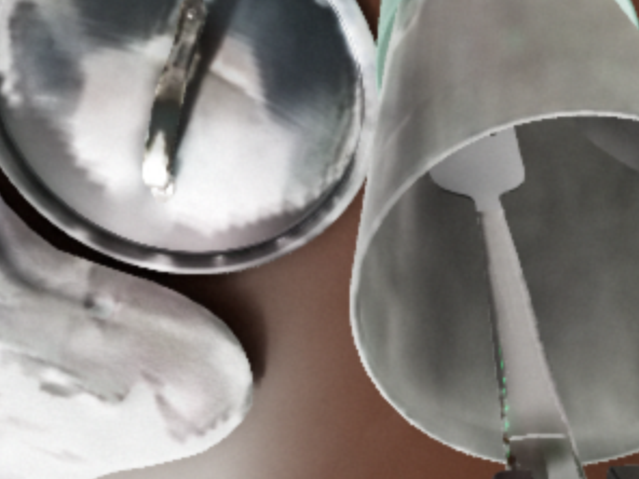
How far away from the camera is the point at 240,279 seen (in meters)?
0.53

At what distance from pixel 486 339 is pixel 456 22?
0.271 ft

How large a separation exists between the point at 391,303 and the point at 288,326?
12.07 inches

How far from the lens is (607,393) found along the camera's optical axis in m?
0.23

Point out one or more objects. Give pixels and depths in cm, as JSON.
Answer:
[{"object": "pot lid", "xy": [206, 113], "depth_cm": 46.4}]

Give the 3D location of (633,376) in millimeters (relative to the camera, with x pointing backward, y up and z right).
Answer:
(-230, -34, 78)

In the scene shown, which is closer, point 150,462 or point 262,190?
point 262,190

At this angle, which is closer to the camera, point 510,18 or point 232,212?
point 510,18

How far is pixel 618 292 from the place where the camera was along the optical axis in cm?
25.7

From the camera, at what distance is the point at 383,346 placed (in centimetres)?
21.8

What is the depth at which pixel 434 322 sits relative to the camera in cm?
24.9

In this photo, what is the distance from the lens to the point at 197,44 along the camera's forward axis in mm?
439

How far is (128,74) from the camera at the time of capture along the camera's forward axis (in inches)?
18.02

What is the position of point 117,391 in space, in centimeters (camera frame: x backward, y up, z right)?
(-52.0, -8.1, -10.6)

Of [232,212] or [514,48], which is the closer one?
[514,48]

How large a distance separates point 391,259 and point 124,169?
0.863ft

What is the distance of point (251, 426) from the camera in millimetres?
578

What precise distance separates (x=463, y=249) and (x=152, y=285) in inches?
10.35
